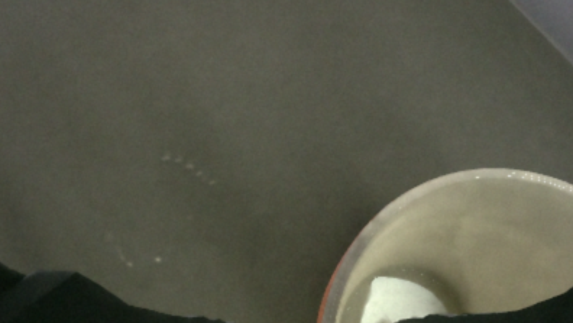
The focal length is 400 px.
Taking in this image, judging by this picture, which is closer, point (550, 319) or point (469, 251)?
point (550, 319)

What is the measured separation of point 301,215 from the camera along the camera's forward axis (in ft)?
0.63

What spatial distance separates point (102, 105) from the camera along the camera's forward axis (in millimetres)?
214

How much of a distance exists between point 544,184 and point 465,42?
161mm

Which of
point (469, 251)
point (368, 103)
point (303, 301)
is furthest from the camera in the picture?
point (368, 103)

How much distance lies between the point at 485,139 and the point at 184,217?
15.7 centimetres

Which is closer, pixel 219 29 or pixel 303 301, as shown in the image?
pixel 303 301

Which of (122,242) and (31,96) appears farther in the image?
(31,96)

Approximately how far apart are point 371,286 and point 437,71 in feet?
0.40

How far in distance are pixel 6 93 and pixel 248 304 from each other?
0.16 m

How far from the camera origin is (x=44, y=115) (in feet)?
0.70

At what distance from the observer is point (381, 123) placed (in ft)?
0.68

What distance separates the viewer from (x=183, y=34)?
0.23 meters

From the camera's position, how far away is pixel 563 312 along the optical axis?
0.03m

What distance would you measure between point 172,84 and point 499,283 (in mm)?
179

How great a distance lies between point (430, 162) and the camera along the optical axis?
0.654 feet

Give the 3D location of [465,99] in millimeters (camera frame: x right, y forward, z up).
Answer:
(97, 211, 34)

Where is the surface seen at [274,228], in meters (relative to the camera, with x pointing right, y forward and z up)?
(-0.005, 0.190, -0.031)

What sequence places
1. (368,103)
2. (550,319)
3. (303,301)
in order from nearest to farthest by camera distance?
(550,319) < (303,301) < (368,103)

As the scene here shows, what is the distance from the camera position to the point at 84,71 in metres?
0.22

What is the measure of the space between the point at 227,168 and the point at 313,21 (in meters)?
0.10

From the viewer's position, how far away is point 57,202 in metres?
0.20

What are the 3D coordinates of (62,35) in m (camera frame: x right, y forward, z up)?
(-0.121, 0.229, 0.068)
